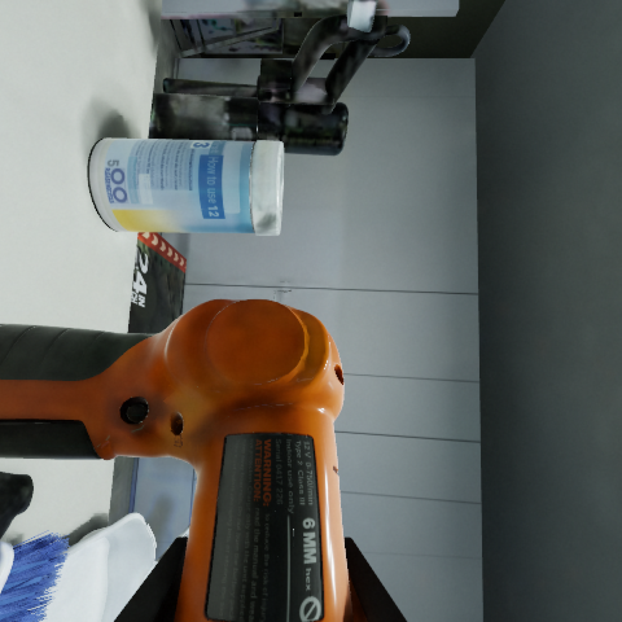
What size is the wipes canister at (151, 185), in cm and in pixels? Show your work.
Physical span ≈ 18.0 cm
Endpoints: (88, 184), (251, 187)
Span in the image = √((251 − 88)² + (187 − 184)²) = 163 px
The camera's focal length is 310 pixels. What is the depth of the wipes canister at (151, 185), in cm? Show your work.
Depth = focal length × physical span / span in the image = 310 × 18.0 / 163 = 34.2 cm
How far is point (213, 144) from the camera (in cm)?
34.0
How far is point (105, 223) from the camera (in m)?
0.371
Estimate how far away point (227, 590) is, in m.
0.076
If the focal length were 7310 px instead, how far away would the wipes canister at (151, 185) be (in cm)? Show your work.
Depth = focal length × physical span / span in the image = 7310 × 18.0 / 163 = 807.2 cm
